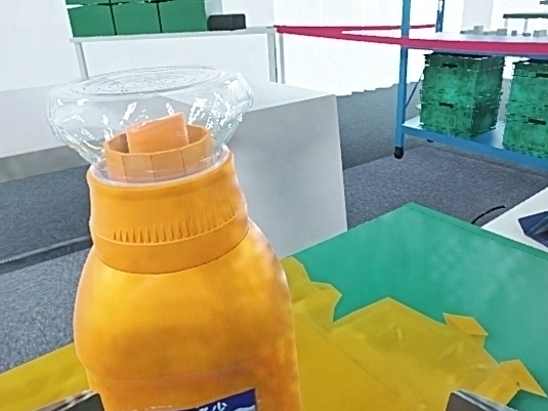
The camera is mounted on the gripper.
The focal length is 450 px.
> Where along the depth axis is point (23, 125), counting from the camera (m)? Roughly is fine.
1.3 metres
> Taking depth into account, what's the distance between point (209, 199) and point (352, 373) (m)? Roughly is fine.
0.3 metres
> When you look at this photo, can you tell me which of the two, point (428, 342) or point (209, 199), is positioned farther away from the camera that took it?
point (428, 342)
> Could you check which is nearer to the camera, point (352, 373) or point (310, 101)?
point (352, 373)
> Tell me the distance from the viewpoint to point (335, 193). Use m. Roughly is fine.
1.7 metres
